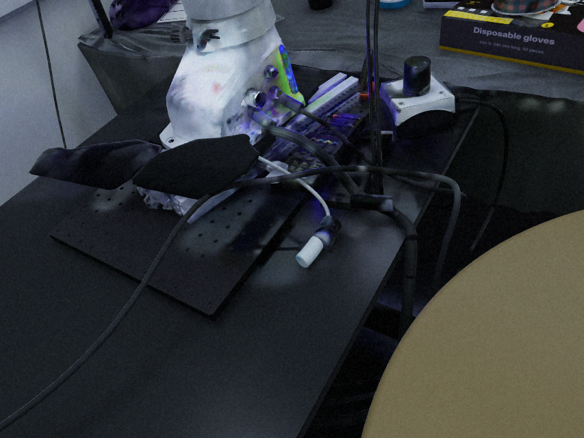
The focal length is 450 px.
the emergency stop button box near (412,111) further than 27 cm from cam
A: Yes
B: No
A: Yes
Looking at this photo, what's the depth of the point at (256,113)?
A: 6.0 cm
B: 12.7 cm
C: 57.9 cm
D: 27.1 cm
C: 57.9 cm
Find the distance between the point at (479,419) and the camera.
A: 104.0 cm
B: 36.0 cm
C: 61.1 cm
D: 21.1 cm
B: 36.0 cm
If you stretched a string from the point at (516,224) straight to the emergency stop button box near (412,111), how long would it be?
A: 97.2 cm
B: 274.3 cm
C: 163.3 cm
A: 97.2 cm
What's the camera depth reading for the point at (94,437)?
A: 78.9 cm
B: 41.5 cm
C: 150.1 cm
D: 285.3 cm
B: 41.5 cm
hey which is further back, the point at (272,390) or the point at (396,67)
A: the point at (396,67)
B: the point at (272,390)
A: the point at (396,67)
